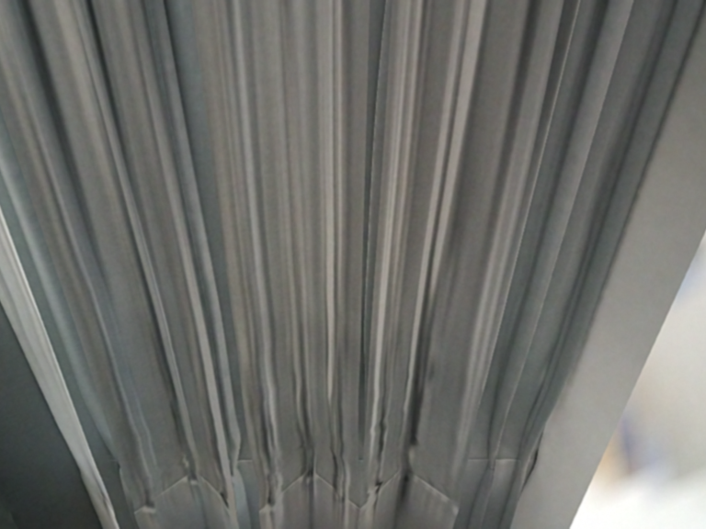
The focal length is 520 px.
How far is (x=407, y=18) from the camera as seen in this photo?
926mm

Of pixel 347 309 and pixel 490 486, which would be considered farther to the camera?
pixel 490 486

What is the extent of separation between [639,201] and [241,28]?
912 millimetres

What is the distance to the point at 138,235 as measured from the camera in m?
1.17

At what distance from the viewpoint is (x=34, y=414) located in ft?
4.77

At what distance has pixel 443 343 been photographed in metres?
1.38

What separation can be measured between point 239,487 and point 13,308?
90.4 centimetres

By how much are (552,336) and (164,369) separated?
42.55 inches

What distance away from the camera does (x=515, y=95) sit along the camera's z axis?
1.02 m

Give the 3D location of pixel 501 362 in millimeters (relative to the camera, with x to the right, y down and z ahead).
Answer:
(434, 287, 1541)

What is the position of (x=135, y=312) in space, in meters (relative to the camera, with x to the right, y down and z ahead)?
(-0.538, 0.119, 1.266)

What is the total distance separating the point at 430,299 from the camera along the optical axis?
1.34 meters

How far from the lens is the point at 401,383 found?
145.2 centimetres

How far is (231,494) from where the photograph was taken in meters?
1.53

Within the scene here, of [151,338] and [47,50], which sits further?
[151,338]

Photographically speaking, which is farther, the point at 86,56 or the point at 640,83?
the point at 640,83

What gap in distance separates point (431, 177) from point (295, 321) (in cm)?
50.7

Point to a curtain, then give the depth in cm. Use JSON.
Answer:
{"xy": [152, 431], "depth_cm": 144.9}
